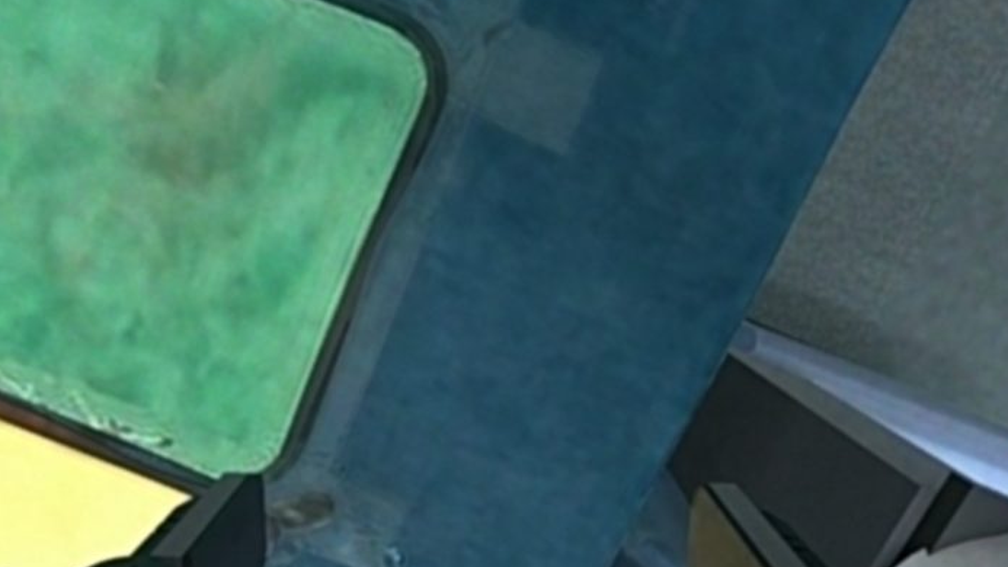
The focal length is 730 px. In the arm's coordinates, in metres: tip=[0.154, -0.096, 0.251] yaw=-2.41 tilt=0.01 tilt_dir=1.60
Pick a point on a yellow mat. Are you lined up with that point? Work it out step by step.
Yellow mat: pixel (141, 463)
Spot straight below the gripper: (480, 303)
Error right in the image ≈ -0.201 m
Error up in the image ≈ -0.099 m
Image right, in the arm's axes = (cos(yaw), sin(yaw)) = (cos(-2.41), sin(-2.41)) = (-0.744, -0.668)
Image up, in the arm's axes = (-sin(yaw), cos(yaw)) = (0.668, -0.744)
Move = error right × image right + error up × image up = -0.201 × (-0.744, -0.668) + (-0.099) × (0.668, -0.744) = (0.083, 0.208) m
New position = tip + move = (0.154, -0.096) + (0.083, 0.208) = (0.237, 0.112) m
Length of the move = √(0.083² + 0.208²) = 0.224 m
Lined up (within 0.02 m)? 0.224 ≥ 0.02, so no
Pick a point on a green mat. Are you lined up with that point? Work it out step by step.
Green mat: pixel (146, 13)
Spot straight below the gripper: (480, 303)
Error right in the image ≈ -0.178 m
Error up in the image ≈ 0.152 m
Image right, in the arm's axes = (cos(yaw), sin(yaw)) = (cos(-2.41), sin(-2.41)) = (-0.744, -0.668)
Image up, in the arm's axes = (-sin(yaw), cos(yaw)) = (0.668, -0.744)
Move = error right × image right + error up × image up = -0.178 × (-0.744, -0.668) + 0.152 × (0.668, -0.744) = (0.234, 0.006) m
New position = tip + move = (0.154, -0.096) + (0.234, 0.006) = (0.388, -0.090) m
Length of the move = √(0.234² + 0.006²) = 0.234 m
Lined up (within 0.02 m)? 0.234 ≥ 0.02, so no
